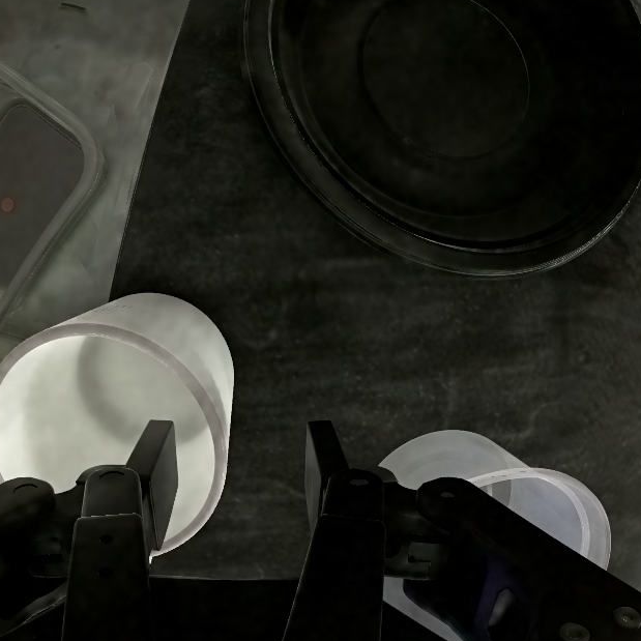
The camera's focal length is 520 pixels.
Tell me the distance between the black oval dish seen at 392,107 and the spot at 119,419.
Roughly 18.8cm in a straight line.
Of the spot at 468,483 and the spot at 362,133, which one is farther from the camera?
That's the spot at 362,133.
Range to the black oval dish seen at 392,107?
About 21.3cm.
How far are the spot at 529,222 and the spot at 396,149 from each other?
Straight line: 6.6cm.
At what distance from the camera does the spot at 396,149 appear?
I'd estimate 21.9cm.
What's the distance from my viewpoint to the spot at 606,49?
19.5cm from the camera.
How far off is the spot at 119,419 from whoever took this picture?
Its depth is about 22.3cm.
